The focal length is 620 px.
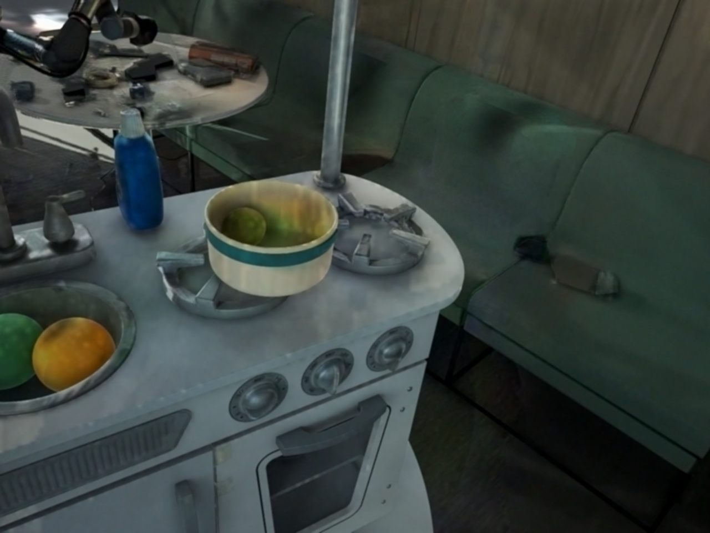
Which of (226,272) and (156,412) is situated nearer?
(156,412)

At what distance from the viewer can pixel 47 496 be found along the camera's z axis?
1.616ft

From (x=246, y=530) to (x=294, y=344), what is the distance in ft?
0.85

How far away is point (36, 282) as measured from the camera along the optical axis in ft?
1.93

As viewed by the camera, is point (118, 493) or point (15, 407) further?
point (118, 493)

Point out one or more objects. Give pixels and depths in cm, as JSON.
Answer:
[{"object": "blue bottle", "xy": [136, 194], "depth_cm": 64.8}, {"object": "cream bowl", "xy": [309, 220], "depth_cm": 63.8}]

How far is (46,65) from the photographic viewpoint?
1.66m

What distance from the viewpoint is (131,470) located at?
531 mm

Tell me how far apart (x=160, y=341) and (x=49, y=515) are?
163 millimetres

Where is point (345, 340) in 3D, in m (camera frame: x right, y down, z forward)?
(-0.009, 0.070, 0.585)

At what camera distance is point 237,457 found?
599 millimetres

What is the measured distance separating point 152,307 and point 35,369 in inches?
4.37

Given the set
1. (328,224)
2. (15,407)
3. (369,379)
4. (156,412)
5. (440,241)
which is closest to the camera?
(15,407)

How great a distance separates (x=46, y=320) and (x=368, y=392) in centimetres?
33.1

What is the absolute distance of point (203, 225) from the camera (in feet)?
2.16

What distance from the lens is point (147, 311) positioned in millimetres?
576

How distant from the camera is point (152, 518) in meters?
0.58

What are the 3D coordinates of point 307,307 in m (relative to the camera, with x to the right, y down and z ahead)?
(-0.047, 0.041, 0.605)
